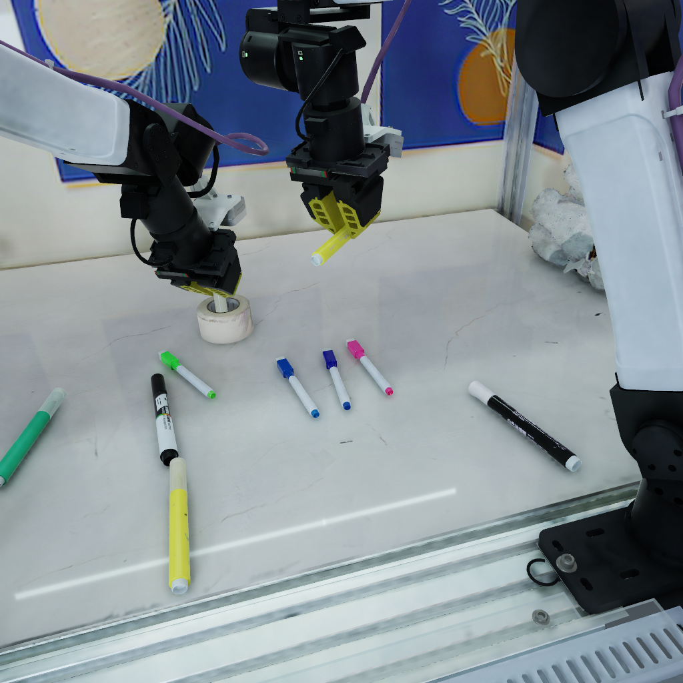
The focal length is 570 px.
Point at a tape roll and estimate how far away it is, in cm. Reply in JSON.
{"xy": [213, 332], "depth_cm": 73.2}
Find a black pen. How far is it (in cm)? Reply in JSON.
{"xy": [511, 413], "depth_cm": 58.3}
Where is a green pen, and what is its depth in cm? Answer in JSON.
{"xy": [35, 427], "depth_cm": 58.7}
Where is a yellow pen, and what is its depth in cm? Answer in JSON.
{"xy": [181, 533], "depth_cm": 46.6}
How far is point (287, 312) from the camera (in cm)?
80.7
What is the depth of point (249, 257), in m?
0.977
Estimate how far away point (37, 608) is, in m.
0.428
